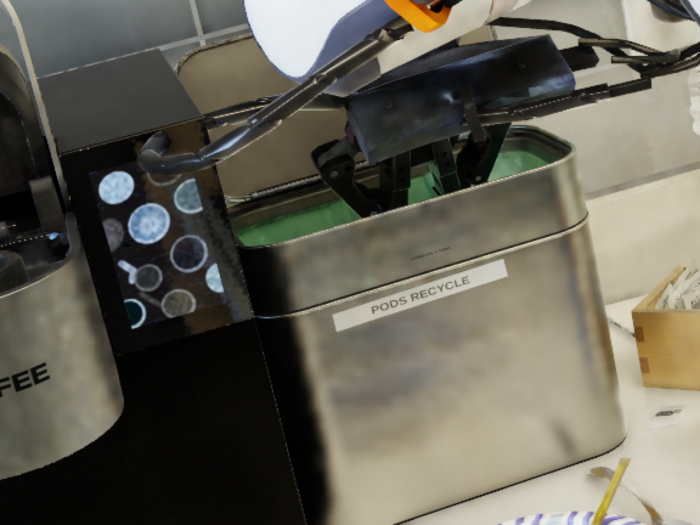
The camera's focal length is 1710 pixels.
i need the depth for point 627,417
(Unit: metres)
1.222 metres

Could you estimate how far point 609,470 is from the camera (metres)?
1.126 metres

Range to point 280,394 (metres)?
1.111 metres

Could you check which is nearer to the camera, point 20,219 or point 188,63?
point 20,219

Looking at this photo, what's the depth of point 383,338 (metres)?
1.105 metres

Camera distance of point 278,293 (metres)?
1.081 metres

